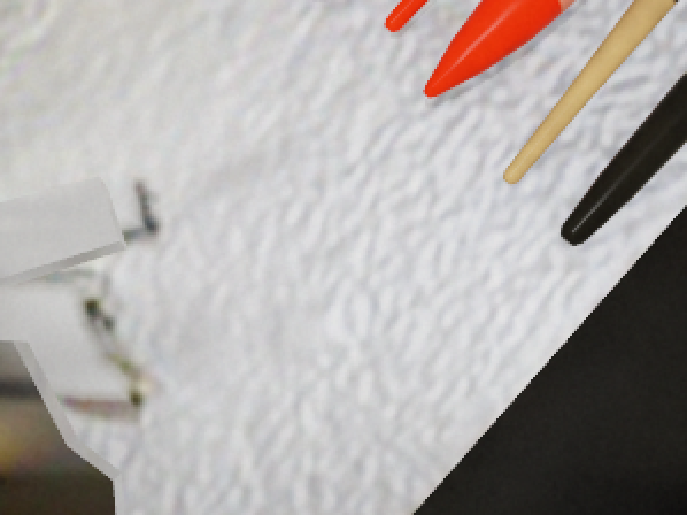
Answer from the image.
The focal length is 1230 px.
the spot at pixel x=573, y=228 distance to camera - 0.25 m
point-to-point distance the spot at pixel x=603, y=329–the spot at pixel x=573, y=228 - 0.53 m
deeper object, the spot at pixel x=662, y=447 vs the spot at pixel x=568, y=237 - the spot at pixel x=662, y=447
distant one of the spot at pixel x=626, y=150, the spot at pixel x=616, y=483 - the spot at pixel x=616, y=483
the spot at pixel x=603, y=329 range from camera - 0.77 m
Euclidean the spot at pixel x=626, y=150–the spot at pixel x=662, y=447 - 0.55 m
